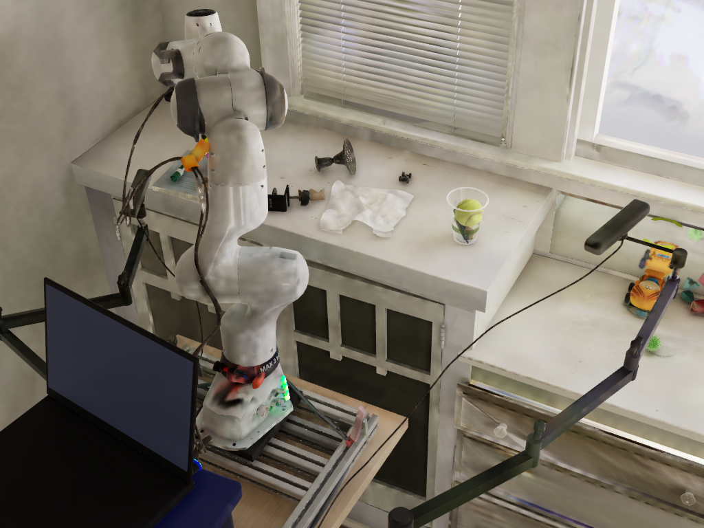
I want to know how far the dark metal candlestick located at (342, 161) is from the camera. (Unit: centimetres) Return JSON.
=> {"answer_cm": 240}
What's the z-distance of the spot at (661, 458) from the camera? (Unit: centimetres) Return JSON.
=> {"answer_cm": 209}
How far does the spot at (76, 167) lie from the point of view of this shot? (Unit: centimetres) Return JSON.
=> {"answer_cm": 250}
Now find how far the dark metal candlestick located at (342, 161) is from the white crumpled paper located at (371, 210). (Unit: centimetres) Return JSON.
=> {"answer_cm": 19}
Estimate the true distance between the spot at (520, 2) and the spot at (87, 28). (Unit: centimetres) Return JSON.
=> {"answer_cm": 108}
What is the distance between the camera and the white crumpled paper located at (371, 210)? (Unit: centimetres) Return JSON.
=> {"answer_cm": 229}
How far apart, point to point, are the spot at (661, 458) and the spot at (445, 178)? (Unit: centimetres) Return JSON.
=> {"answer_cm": 84}
